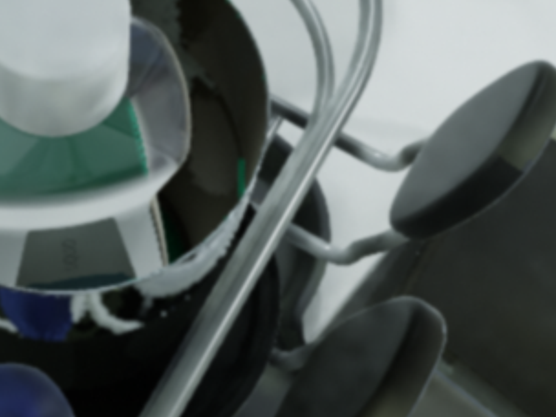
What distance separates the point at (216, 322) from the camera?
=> The point at (216, 322) sits about 22.9 centimetres away.
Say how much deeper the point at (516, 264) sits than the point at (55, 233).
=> Roughly 28.2 centimetres farther from the camera.
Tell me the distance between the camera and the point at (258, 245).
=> About 23.5 centimetres.
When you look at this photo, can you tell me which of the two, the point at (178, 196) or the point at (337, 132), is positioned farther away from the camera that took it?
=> Farther: the point at (178, 196)
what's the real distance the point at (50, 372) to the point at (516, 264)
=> I get 28.4 centimetres.
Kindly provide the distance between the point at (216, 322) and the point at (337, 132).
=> ~4.7 centimetres
